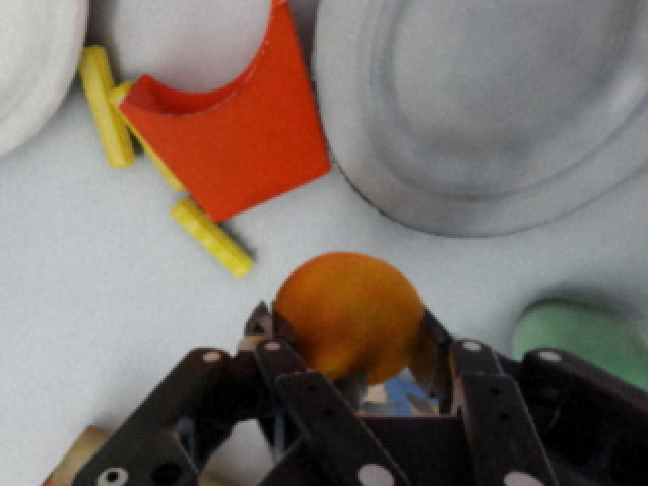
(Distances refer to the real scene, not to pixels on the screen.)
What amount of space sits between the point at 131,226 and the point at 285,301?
0.397 feet

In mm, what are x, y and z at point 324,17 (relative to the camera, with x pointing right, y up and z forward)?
(-4, 81, 166)

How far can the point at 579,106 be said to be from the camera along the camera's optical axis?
213 millimetres

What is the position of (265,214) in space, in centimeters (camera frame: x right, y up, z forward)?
(-3.5, 1.3, 22.4)

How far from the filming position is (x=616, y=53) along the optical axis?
0.20 meters

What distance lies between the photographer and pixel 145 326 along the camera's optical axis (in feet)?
0.82

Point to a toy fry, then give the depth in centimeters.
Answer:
(100, 72), 17.5 centimeters

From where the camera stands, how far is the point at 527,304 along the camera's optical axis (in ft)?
0.88

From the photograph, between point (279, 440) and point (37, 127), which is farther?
point (37, 127)

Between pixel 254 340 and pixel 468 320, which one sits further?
pixel 468 320

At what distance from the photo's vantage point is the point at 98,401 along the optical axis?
0.28m

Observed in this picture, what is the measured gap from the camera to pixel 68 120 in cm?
19.0

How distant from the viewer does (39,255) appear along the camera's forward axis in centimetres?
21.9

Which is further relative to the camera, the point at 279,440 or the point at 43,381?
the point at 43,381

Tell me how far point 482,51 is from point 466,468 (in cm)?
16.9

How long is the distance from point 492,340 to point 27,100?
0.931ft

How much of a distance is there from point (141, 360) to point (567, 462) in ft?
0.79

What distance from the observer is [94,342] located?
0.25 meters
